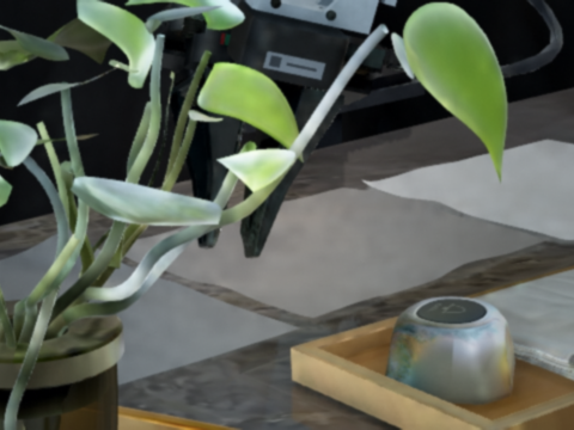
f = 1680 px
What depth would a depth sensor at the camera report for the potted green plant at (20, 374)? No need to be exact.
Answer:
around 20 inches
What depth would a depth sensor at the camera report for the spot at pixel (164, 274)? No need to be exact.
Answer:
around 40 inches
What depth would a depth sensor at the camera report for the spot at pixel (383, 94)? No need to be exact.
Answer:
around 57 inches
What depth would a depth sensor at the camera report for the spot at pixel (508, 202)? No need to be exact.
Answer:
around 45 inches
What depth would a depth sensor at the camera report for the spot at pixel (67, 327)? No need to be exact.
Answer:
around 21 inches
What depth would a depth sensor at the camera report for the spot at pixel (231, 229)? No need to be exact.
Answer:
around 43 inches
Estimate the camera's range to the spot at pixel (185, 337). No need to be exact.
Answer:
around 35 inches
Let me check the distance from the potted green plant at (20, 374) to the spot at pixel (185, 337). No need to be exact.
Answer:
around 15 inches
